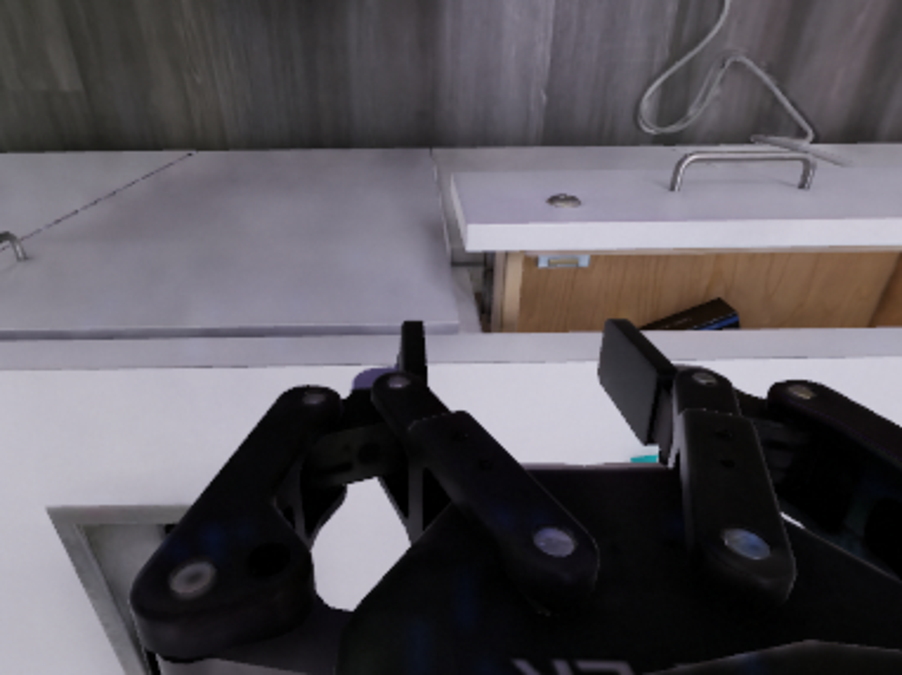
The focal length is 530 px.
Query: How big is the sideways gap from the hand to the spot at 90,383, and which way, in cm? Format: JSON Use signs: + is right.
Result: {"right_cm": -24}
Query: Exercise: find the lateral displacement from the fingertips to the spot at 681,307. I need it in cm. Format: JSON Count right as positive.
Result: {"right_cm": 22}
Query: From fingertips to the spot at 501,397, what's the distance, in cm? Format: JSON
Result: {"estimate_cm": 18}
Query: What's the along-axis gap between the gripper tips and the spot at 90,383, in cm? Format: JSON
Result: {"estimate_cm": 14}
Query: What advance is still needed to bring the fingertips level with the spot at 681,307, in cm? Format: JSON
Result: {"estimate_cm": 30}
